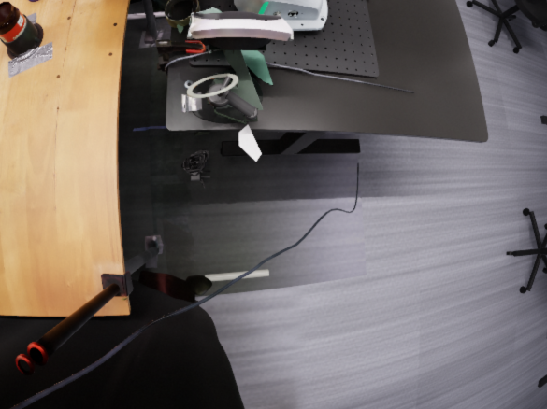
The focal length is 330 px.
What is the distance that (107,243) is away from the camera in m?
0.598

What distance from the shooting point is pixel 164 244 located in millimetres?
1437

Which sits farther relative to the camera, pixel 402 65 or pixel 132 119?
pixel 132 119

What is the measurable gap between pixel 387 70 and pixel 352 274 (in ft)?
3.662

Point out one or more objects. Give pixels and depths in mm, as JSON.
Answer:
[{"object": "ring", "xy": [224, 94], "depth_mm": 572}, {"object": "dark holder", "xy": [35, 31], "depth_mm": 544}]

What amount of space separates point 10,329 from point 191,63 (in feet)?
2.634

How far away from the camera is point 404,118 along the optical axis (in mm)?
767

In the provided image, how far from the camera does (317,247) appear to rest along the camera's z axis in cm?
158.9

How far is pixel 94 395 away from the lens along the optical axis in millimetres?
436

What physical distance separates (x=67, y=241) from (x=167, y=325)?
47.1 cm

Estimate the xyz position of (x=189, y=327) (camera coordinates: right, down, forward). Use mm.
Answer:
(-272, 393, 979)

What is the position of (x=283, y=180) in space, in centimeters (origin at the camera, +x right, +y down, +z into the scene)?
(4.9, -11.4, 156.8)

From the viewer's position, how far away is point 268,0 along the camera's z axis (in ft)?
1.879

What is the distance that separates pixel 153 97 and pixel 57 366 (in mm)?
1277

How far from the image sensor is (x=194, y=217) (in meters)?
1.472

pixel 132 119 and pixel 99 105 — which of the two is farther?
pixel 132 119

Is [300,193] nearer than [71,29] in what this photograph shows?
No

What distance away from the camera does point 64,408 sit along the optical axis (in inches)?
14.62
